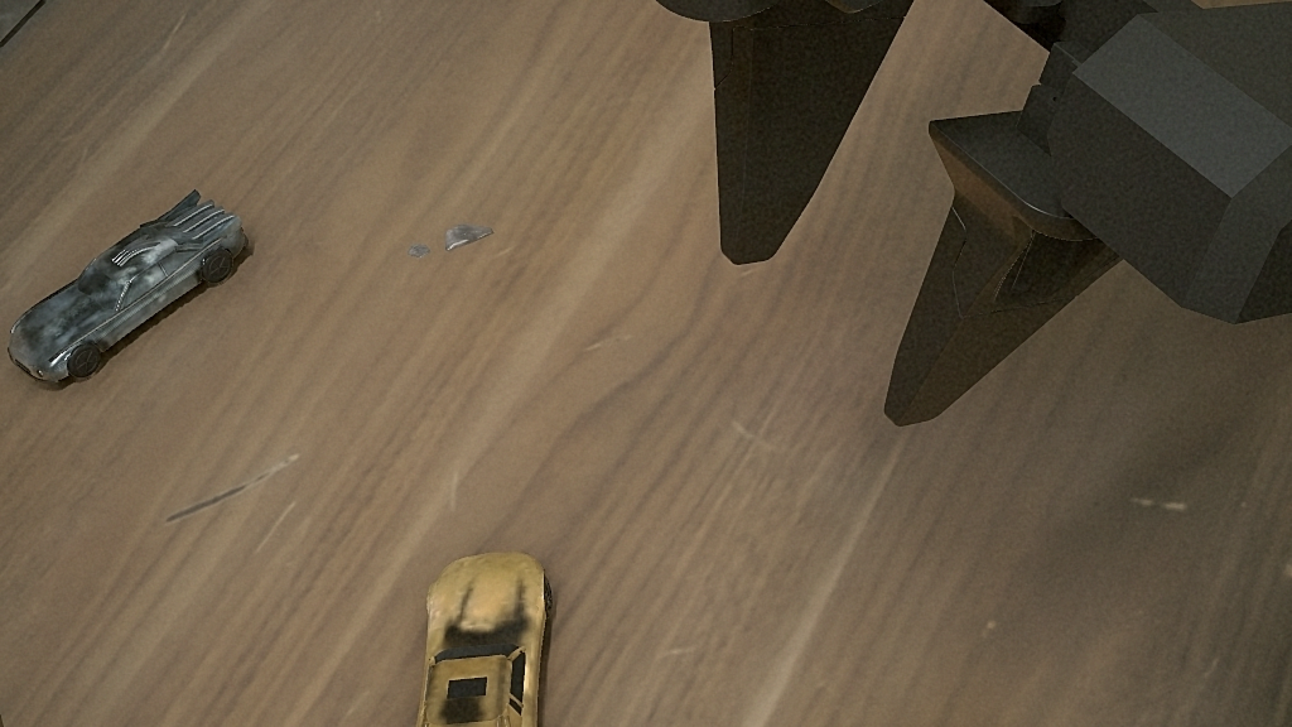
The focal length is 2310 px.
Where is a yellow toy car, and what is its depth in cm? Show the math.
Location: (476, 619)
Endpoints: (427, 636), (540, 645)
Size in the image = √((540 − 427)² + (645 − 636)²) = 113 px
Actual size ≈ 2.7 cm
Distance = focal length × actual size / size in the image = 2310 × 2.7 / 113 = 55.2 cm
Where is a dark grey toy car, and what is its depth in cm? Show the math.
Location: (43, 355)
Endpoints: (19, 368), (233, 215)
Size in the image = √((233 − 19)² + (368 − 215)²) = 263 px
Actual size ≈ 7.6 cm
Distance = focal length × actual size / size in the image = 2310 × 7.6 / 263 = 66.8 cm
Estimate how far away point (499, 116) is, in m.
0.710
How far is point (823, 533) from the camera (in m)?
0.563
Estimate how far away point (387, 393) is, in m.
0.627
